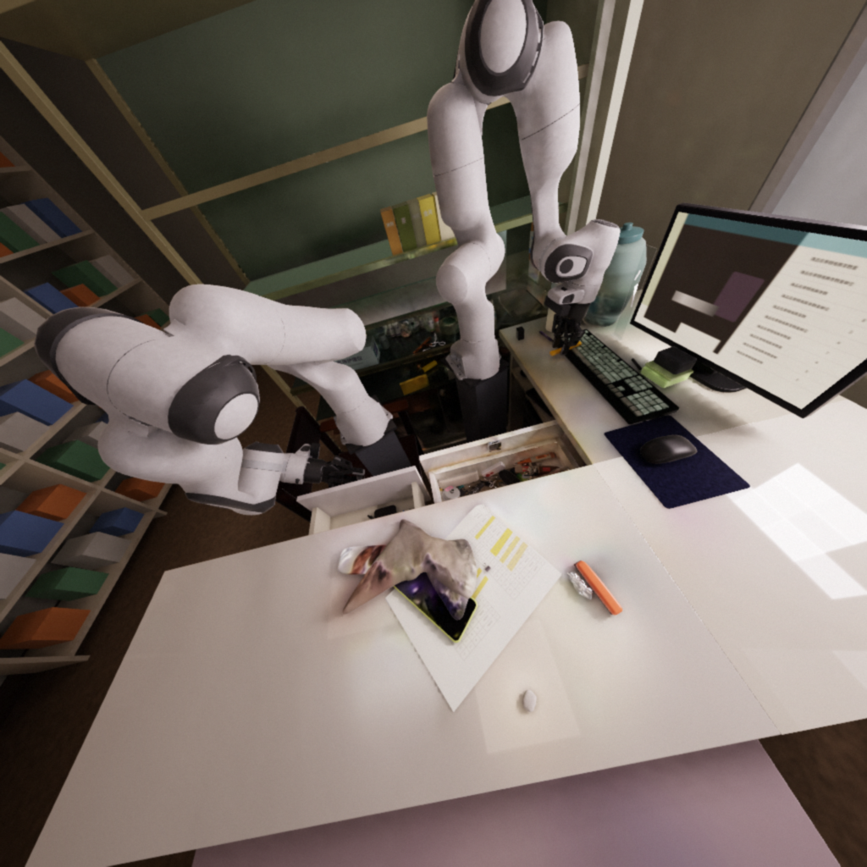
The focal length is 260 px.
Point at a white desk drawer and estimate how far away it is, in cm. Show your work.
Position in the image: (477, 455)
Opposite edges: (427, 478), (564, 443)
Apparent size = √((564 − 427)² + (478 − 443)²) = 141 px
True size ≈ 44.4 cm
Depth = focal length × true size / apparent size = 260 × 44.4 / 141 = 81.9 cm
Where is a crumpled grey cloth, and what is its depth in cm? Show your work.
Position in the image: (429, 551)
Opposite edges: (370, 566), (476, 571)
Apparent size = √((476 − 370)² + (571 − 566)²) = 106 px
True size ≈ 22.4 cm
Depth = focal length × true size / apparent size = 260 × 22.4 / 106 = 54.9 cm
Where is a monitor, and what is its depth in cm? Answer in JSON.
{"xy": [762, 326], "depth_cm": 54.4}
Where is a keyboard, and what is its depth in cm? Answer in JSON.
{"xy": [626, 396], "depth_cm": 71.7}
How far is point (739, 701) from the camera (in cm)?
36.4
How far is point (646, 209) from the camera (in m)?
1.148
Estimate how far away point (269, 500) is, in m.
0.644
